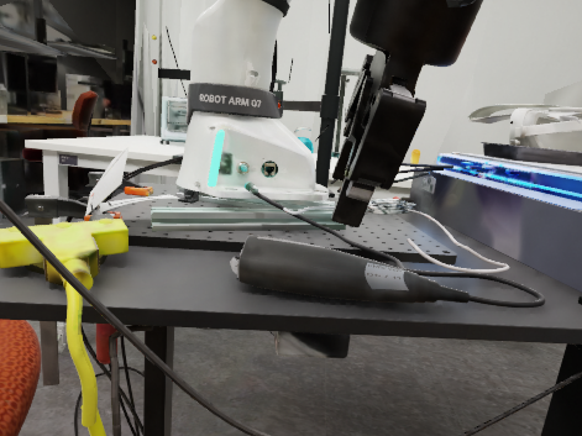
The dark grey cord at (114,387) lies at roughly thirty-two centimetres from the camera.
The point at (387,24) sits twenty-four centimetres from the camera.
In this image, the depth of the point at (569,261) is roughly forty-nine centimetres.
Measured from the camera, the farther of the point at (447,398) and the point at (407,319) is the point at (447,398).
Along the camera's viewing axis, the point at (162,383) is sixty-three centimetres out.
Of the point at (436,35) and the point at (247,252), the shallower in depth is the point at (436,35).
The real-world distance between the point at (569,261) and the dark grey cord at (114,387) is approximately fifty centimetres.
